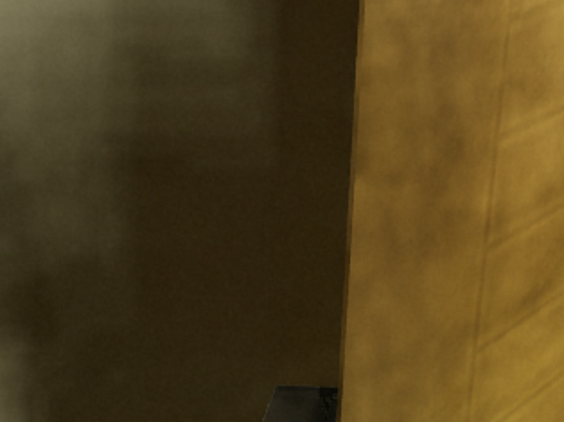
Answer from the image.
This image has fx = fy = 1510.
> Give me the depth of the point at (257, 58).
26 cm
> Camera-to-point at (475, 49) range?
11 cm
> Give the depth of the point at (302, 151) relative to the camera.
27 cm
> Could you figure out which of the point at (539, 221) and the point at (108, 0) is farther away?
The point at (108, 0)
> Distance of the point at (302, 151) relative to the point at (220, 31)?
3 cm
